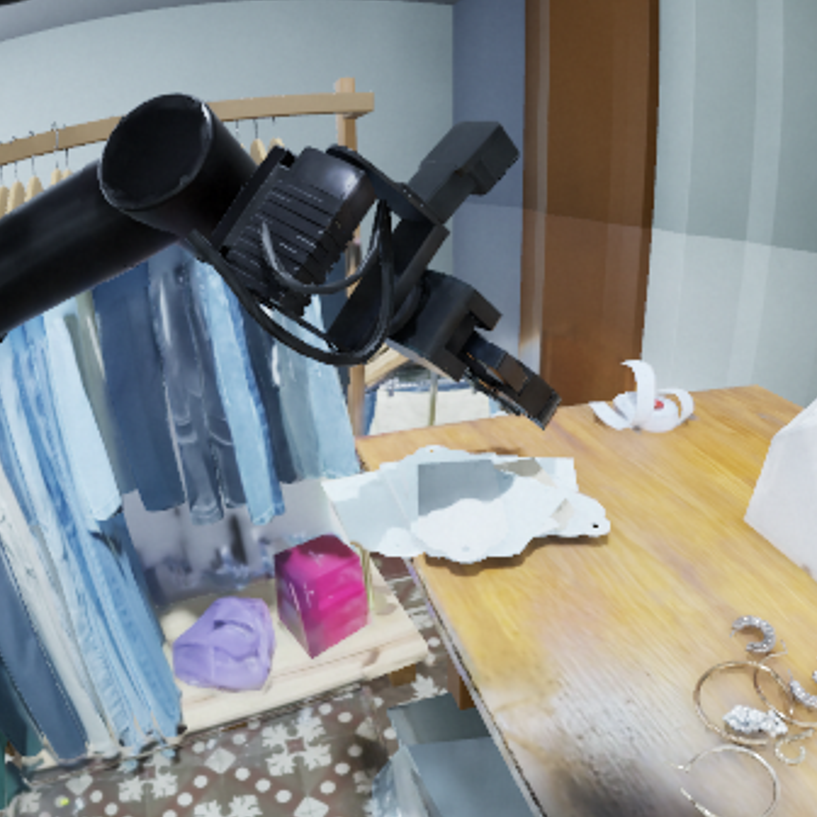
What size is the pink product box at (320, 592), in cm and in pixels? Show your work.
Actual size: about 27.7 cm
Edges: (301, 544), (340, 641)
Size in the image = sqrt((340 - 301)^2 + (641 - 544)^2) = 105 px
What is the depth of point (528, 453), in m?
0.54
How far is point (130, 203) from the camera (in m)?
0.25
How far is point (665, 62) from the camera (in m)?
1.60
